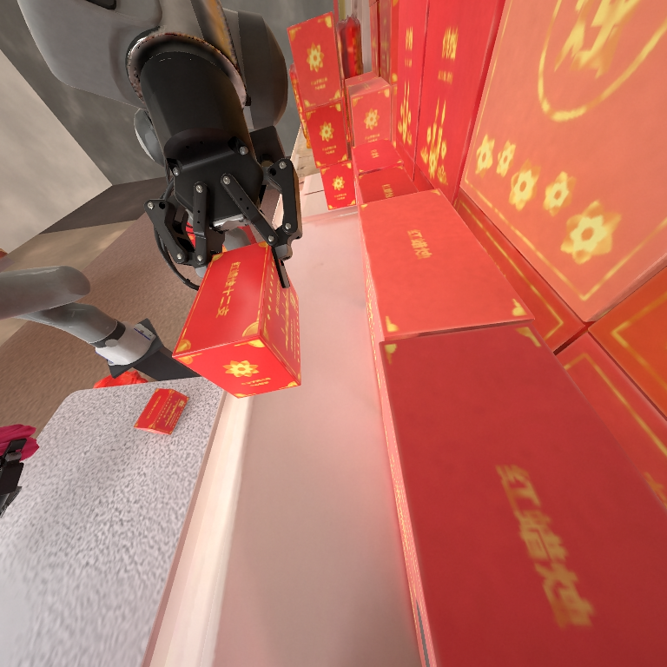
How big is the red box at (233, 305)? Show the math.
Actual size ≈ 14.1 cm
Edges: (232, 249), (237, 398)
Apparent size = √((237 − 232)² + (398 − 249)²) = 149 px
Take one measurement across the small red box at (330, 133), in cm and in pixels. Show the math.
Actual size ≈ 6.5 cm
Edges: (309, 138), (345, 130)
Apparent size = √((345 − 309)² + (138 − 130)²) = 37 px
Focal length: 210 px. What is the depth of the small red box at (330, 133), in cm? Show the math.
Depth = focal length × actual size ÷ apparent size = 210 × 6.5 ÷ 37 = 36.9 cm
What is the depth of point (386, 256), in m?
0.135
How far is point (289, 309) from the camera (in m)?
0.215
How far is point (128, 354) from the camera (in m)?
0.844
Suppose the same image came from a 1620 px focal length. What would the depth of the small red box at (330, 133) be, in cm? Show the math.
Depth = focal length × actual size ÷ apparent size = 1620 × 6.5 ÷ 37 = 284.6 cm
